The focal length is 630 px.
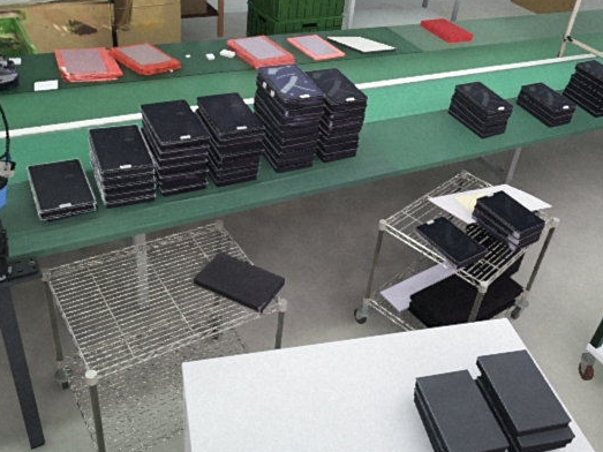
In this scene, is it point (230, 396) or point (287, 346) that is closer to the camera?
point (230, 396)

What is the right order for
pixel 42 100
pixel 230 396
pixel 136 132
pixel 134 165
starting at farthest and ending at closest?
pixel 42 100, pixel 136 132, pixel 134 165, pixel 230 396

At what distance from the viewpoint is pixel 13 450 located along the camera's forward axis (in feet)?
7.240

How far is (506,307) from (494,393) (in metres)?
1.090

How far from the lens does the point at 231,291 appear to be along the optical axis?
201.3 centimetres

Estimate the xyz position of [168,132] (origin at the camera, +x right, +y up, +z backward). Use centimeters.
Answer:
(-42.3, 30.3, -205.7)

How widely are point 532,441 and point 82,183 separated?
1528 mm

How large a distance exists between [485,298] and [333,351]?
0.962 meters

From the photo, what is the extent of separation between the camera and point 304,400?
1712mm

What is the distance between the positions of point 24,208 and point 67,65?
3.258 feet

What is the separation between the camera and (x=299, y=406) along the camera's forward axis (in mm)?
1697

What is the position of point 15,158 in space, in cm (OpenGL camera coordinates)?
(-97.3, 23.3, -223.8)

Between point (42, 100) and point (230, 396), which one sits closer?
point (230, 396)

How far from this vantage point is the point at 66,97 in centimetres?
261.6

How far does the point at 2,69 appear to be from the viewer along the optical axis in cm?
262.1

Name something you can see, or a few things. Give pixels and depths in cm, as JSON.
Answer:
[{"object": "black rectangular slab", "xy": [239, 283], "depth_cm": 204.5}, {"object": "black rectangular slabs", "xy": [528, 225], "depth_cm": 233.8}, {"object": "black tablet", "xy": [120, 151], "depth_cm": 205.6}]

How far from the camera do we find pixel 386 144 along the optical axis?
8.472 feet

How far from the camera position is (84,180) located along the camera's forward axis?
6.844 feet
